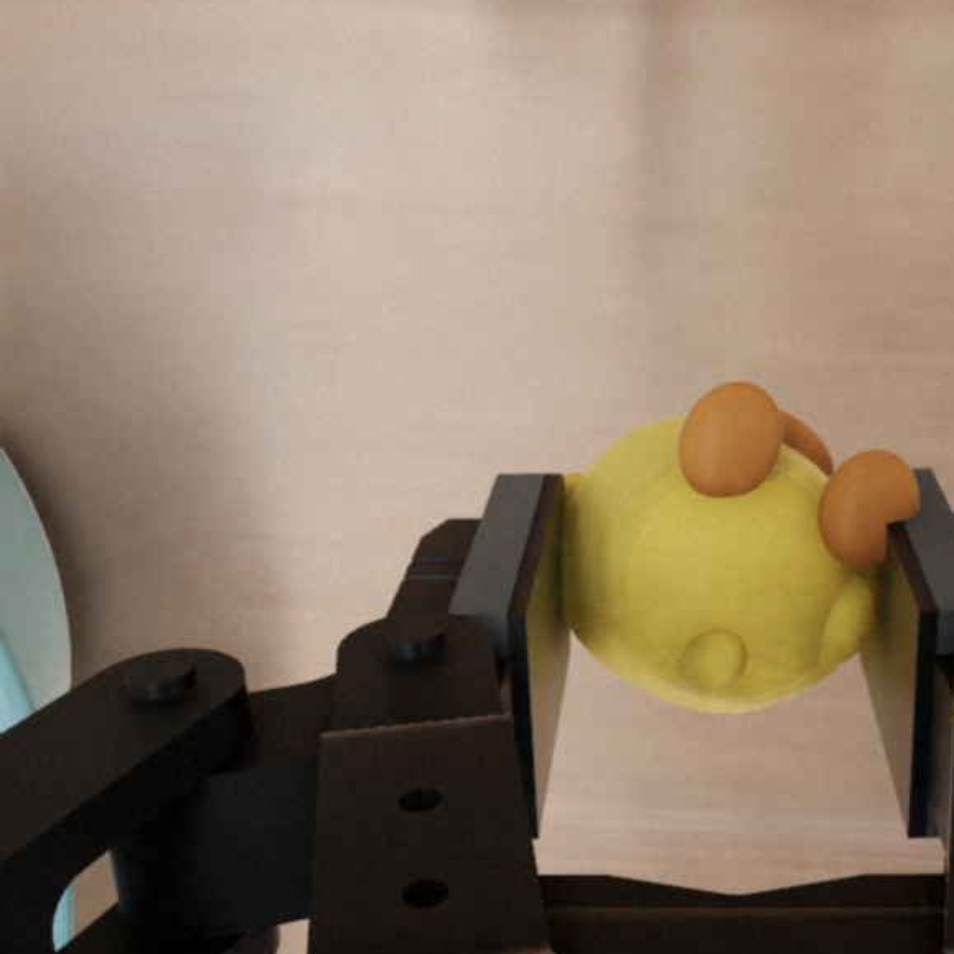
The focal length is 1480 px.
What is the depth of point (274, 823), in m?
0.111
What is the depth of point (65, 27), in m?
0.287
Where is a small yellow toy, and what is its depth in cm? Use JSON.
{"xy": [747, 579], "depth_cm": 13.7}
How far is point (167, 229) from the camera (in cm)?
30.1
